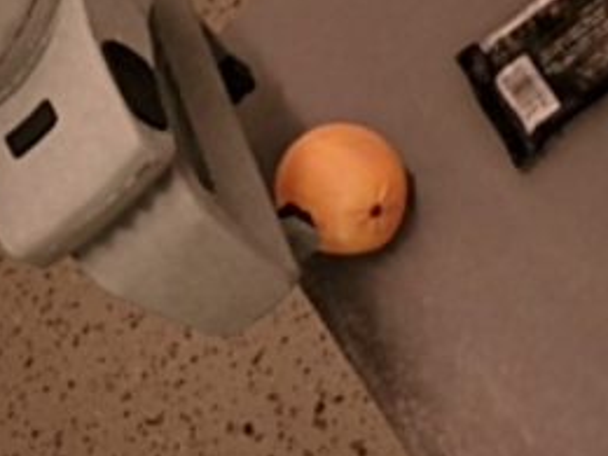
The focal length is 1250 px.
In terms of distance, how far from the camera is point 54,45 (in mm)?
389

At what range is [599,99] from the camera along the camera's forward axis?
1.741 feet

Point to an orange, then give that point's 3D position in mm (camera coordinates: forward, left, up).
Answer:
(356,169), at (541, -22, 25)

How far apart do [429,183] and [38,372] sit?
1.545 metres

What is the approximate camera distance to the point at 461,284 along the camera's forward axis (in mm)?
547

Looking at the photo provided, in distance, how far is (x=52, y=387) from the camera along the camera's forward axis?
198.5 centimetres

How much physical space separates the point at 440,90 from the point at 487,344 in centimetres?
12.7

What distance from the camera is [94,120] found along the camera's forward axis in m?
0.379

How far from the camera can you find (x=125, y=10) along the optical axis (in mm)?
404

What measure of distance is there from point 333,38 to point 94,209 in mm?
282

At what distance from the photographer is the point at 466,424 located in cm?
52.3

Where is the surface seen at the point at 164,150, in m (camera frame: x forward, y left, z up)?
(0.381, 0.042, 0.024)

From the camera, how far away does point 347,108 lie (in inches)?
24.35

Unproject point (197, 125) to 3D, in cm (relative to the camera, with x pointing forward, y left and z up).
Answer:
(44.9, 3.8, 3.7)

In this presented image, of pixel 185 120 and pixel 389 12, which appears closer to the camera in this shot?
pixel 185 120

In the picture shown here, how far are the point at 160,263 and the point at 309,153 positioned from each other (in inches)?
6.20
